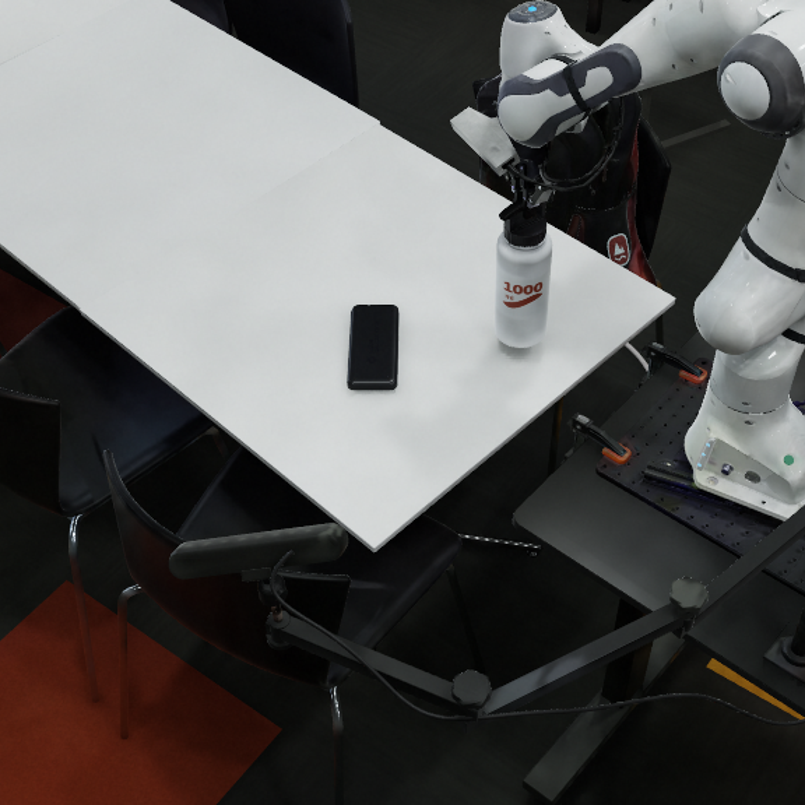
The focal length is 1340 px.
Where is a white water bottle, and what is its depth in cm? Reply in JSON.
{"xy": [517, 327], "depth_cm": 224.4}
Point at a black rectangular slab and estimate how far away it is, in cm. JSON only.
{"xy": [371, 354], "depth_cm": 230.4}
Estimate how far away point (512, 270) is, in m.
2.156
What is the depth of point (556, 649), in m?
2.760
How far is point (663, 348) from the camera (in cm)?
214.5
